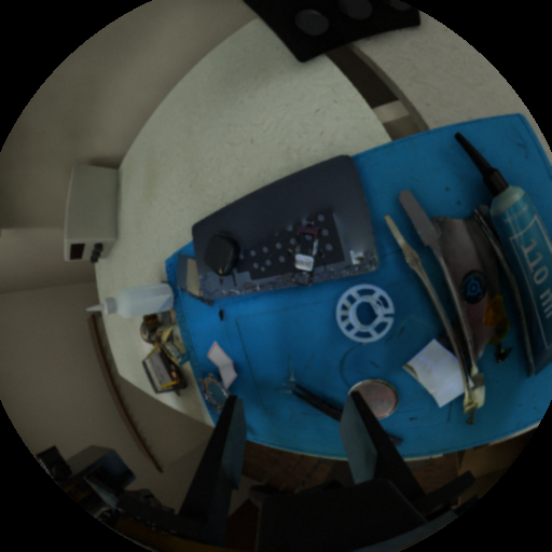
**Question:** What's the camera's distance to point (156, 348)?
**Answer:** 261 millimetres

**Question:** Give me the range from the camera to the grey phone chassis at (337, 204).
**Answer:** 120 millimetres

**Question:** need distance the white paper at (444, 381) to the grey phone chassis at (337, 204)
**Answer:** 135 millimetres

